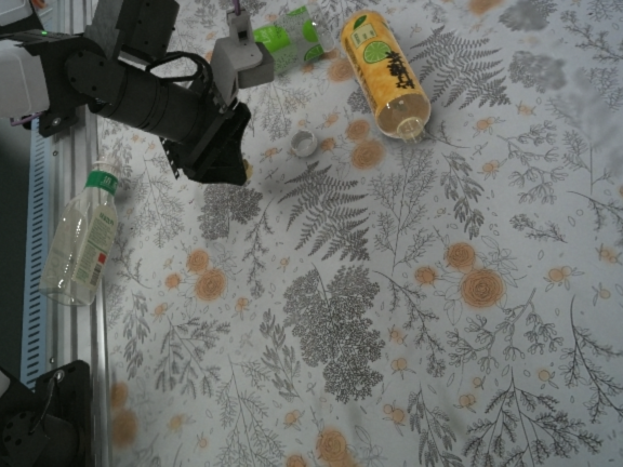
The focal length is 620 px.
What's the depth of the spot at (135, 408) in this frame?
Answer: 68.9cm
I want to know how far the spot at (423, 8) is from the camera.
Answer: 82.6cm
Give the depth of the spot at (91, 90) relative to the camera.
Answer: 53.2cm
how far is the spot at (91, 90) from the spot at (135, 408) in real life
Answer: 35.6cm
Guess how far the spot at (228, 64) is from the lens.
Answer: 60.9cm
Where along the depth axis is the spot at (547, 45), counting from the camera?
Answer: 72.3cm
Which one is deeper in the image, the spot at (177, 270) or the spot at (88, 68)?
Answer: the spot at (177, 270)
